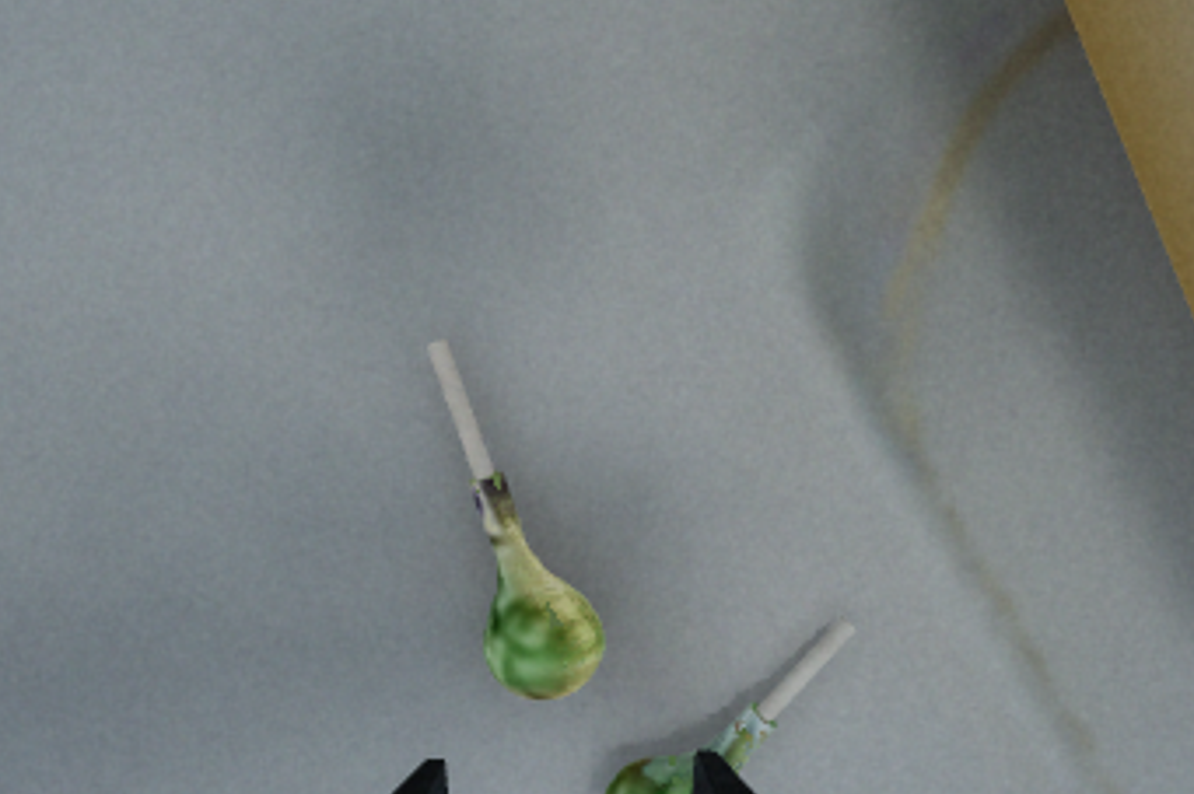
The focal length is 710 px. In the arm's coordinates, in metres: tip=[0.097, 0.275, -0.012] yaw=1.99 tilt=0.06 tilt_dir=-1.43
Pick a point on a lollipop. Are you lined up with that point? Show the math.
Lollipop: pixel (530, 645)
Where the gripper would land: (585, 624)
Gap right in the image ≈ -0.012 m
Gap up in the image ≈ -0.002 m
Image right, in the arm's axes = (cos(yaw), sin(yaw)) = (cos(1.99), sin(1.99)) = (-0.407, 0.913)
Image up, in the arm's axes = (-sin(yaw), cos(yaw)) = (-0.913, -0.407)
Move = gap right * image right + gap up * image up = -0.012 * (-0.407, 0.913) + (-0.002) * (-0.913, -0.407) = (0.007, -0.010) m
New position = tip + move = (0.097, 0.275) + (0.007, -0.010) = (0.104, 0.265) m
Distance to move = sqrt(0.007^2 + (-0.010)^2) = 0.012 m
Lined up (within 0.02 m)? 0.012 < 0.02, so yes
